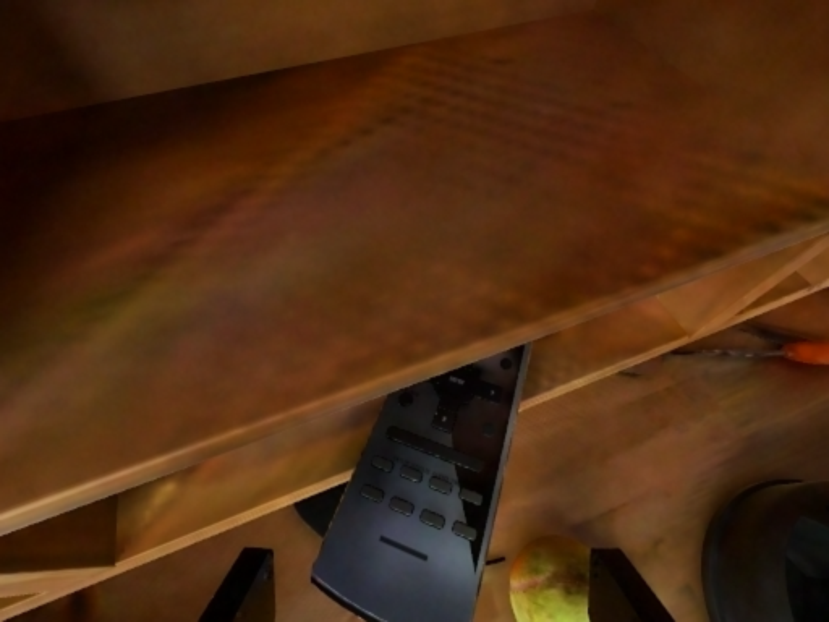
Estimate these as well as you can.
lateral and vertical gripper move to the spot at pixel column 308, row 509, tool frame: 8 cm to the left; 8 cm down
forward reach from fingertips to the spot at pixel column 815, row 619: 10 cm
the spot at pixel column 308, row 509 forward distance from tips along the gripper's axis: 14 cm
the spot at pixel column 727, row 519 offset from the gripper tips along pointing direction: 15 cm
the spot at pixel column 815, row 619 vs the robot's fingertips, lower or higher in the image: lower
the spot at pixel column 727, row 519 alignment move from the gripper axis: 22 cm to the right; 9 cm down
